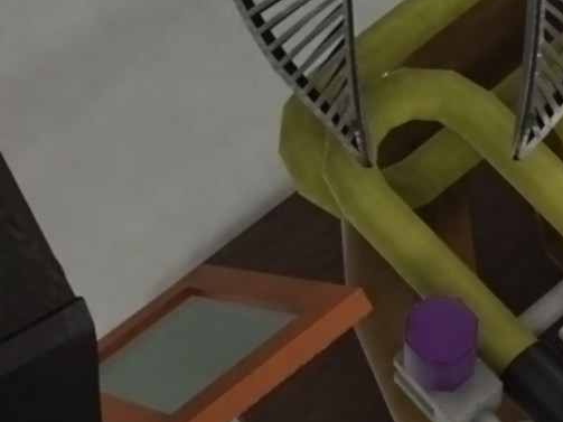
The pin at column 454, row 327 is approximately 15 mm in width.
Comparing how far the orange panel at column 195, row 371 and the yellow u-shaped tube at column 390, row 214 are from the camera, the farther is the yellow u-shaped tube.
